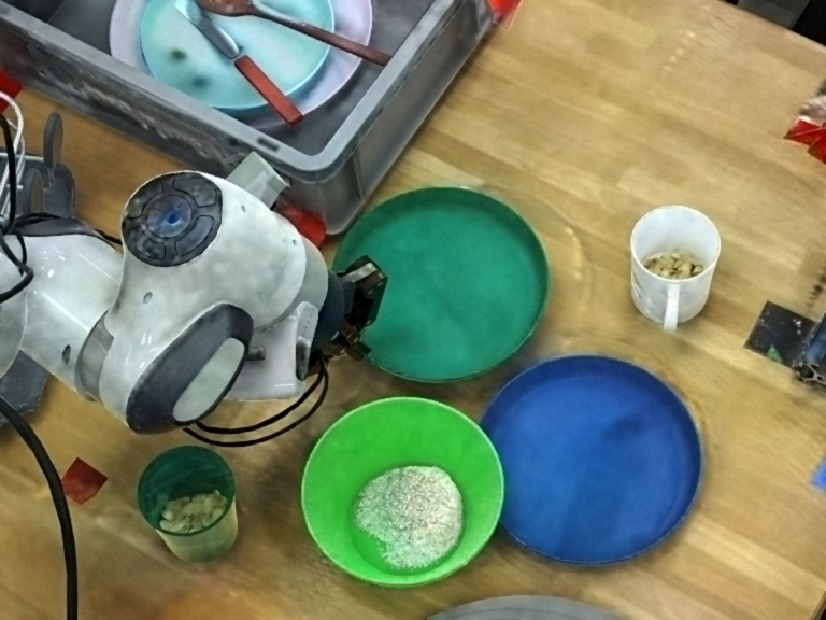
From the blue plate at (566, 469) to the green bowl at (413, 419) it is 0.13 metres.
The real width of the green bowl is about 0.16 metres.
